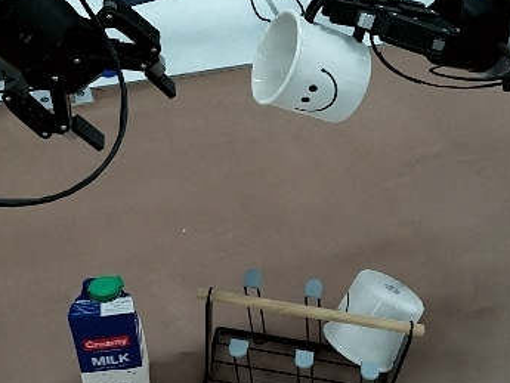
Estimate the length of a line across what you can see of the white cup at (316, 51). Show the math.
True size ≈ 11.7 cm
Opposite edges: (261, 38), (370, 65)
Size in pixels = √((370 − 261)² + (65 − 38)²) = 112 px
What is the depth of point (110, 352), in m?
0.772
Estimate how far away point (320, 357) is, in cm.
94.7
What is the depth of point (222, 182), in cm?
115.4
